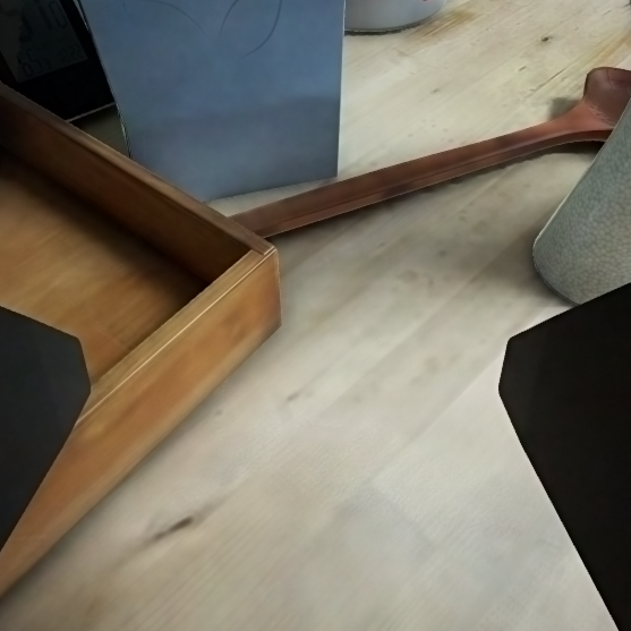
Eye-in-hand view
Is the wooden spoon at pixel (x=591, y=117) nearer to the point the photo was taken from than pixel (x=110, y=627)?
no

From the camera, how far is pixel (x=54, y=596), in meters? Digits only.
0.20

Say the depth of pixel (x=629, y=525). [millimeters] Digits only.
67

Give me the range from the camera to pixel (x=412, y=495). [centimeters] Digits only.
23

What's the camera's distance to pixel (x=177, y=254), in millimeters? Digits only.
281

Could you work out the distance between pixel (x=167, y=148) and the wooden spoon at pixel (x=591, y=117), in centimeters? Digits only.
24

